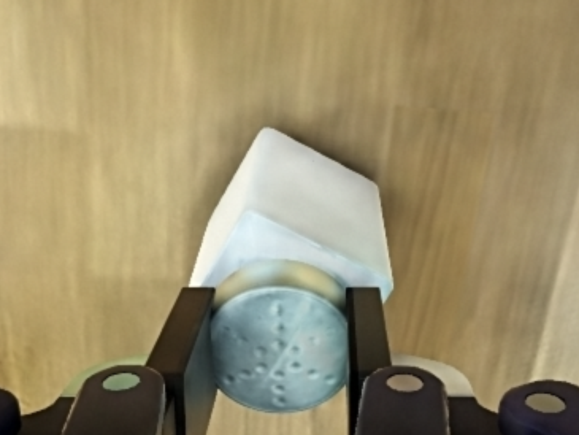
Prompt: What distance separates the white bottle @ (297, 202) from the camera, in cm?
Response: Approximately 16.1 centimeters.

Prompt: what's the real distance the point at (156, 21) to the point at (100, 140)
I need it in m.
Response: I'd say 0.036 meters.

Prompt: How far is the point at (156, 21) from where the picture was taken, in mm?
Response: 186 millimeters from the camera.

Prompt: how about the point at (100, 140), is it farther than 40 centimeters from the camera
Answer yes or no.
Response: no

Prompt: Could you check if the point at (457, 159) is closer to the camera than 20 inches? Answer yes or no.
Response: yes

